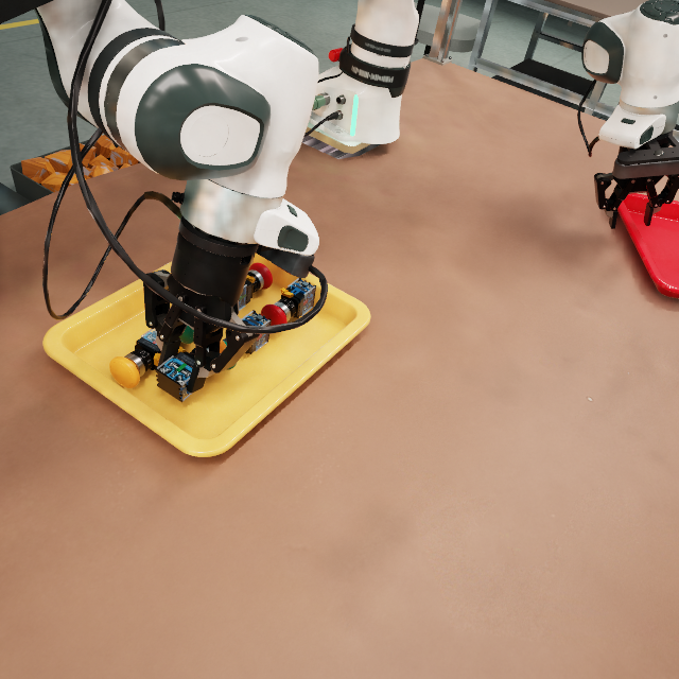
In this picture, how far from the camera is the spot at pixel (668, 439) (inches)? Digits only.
31.4
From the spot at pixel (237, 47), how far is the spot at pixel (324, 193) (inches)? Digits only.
25.0
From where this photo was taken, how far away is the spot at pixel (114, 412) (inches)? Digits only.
27.2
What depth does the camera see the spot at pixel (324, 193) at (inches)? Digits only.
44.1
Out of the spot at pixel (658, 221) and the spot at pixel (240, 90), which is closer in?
spot at pixel (240, 90)
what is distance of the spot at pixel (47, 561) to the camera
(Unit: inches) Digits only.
22.0
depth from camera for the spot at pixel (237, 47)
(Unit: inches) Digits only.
19.3
